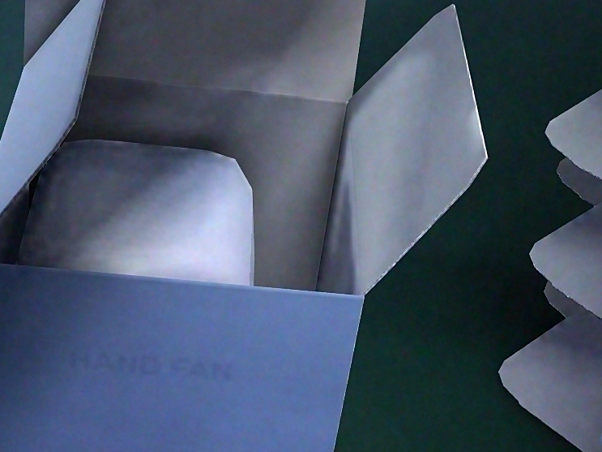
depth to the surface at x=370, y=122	25.1cm
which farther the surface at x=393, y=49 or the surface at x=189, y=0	the surface at x=393, y=49
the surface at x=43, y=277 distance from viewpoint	21.3cm
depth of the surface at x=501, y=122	62.1cm
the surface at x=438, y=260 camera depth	52.8cm
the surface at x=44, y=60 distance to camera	24.6cm
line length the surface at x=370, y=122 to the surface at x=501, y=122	38.1cm
